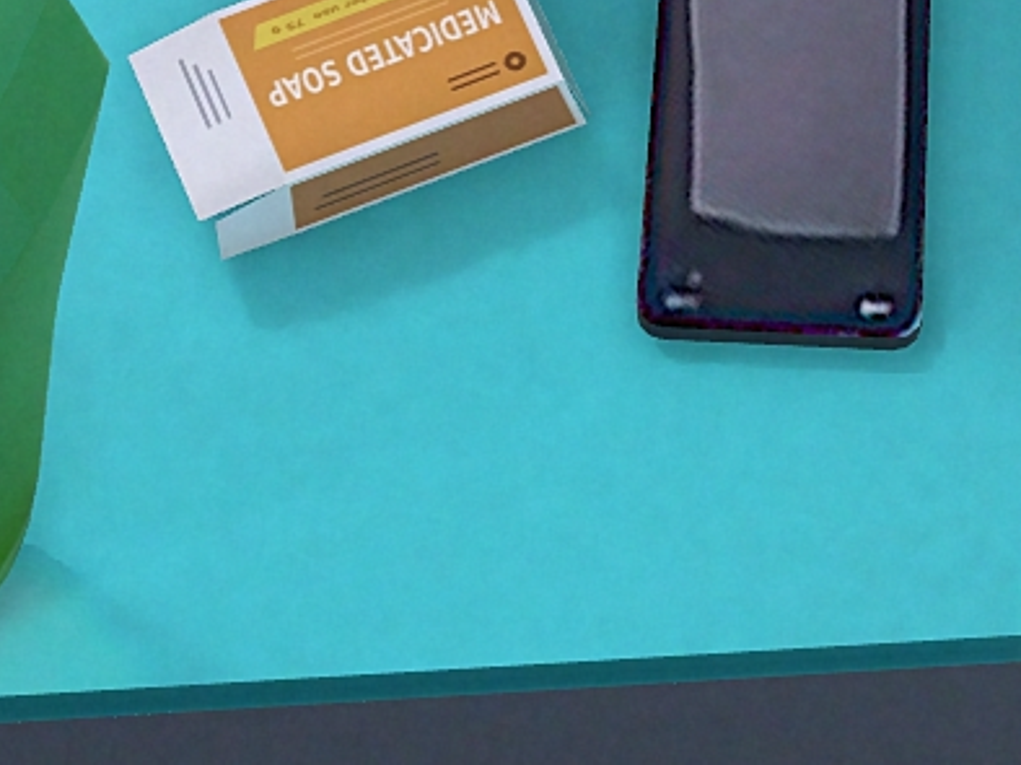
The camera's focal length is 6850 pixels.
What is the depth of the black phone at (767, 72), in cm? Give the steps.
Actual size ≈ 7.8 cm
Endpoints: (653, 70), (927, 77)
Apparent size = √((927 − 653)² + (77 − 70)²) = 274 px
Depth = focal length × actual size ÷ apparent size = 6850 × 7.8 ÷ 274 = 195.0 cm
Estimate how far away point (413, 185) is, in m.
1.93
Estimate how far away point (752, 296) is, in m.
1.91
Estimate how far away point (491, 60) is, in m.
1.92
